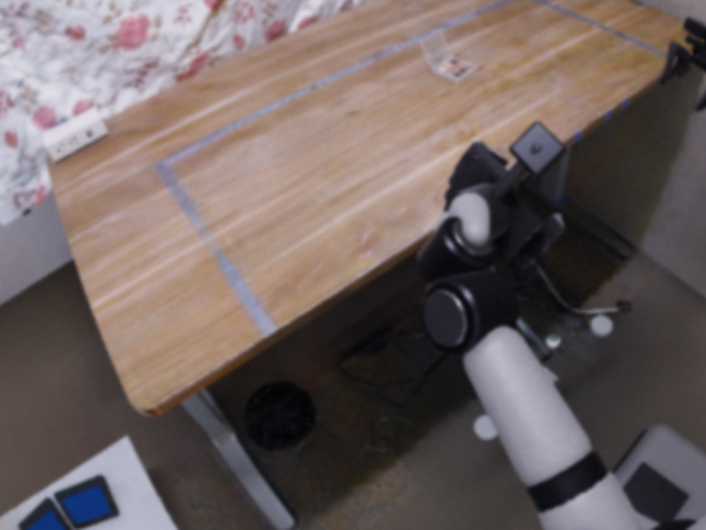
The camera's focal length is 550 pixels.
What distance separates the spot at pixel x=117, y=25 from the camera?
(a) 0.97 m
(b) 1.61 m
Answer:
a
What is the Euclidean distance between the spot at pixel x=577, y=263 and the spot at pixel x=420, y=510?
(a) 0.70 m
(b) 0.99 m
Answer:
b
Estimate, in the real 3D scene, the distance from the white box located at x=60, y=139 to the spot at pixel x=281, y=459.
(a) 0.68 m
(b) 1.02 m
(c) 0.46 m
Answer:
b
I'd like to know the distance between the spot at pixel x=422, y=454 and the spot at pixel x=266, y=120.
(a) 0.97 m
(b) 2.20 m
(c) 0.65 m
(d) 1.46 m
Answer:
a
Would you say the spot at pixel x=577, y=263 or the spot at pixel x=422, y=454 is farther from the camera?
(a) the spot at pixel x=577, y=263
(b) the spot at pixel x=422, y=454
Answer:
a
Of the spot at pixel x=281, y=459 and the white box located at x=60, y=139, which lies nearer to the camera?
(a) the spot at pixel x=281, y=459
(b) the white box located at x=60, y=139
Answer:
b
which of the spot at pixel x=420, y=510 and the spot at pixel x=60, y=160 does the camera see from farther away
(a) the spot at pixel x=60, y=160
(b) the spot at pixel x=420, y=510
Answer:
b
